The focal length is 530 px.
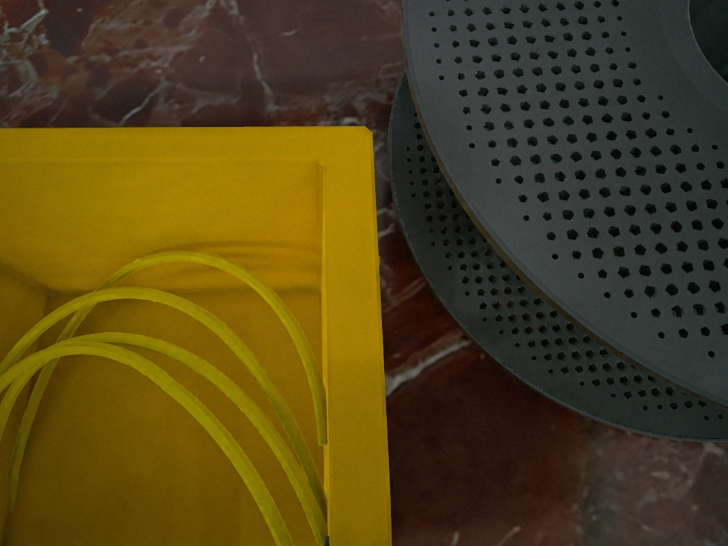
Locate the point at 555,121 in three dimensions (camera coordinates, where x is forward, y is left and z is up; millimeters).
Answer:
(122, -44, 35)

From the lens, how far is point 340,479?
0.288ft

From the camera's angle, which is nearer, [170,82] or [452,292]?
[452,292]

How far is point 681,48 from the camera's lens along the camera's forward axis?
0.128 m

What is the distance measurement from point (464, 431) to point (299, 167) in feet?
0.336

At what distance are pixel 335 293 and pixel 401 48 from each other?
14.5 cm

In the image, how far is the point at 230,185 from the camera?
11.4 cm

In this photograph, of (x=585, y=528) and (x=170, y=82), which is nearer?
(x=585, y=528)

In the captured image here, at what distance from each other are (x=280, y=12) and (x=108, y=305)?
130mm

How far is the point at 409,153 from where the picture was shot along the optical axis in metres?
0.191

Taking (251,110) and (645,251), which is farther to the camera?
(251,110)

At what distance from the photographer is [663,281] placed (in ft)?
0.363

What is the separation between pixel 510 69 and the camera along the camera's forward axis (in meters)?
0.126

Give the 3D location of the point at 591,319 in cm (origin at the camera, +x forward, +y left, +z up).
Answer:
(10.8, -4.6, -1.0)

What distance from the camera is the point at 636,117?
0.401 ft

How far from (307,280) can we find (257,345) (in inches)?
1.02

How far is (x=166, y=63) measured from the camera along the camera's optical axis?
8.05 inches
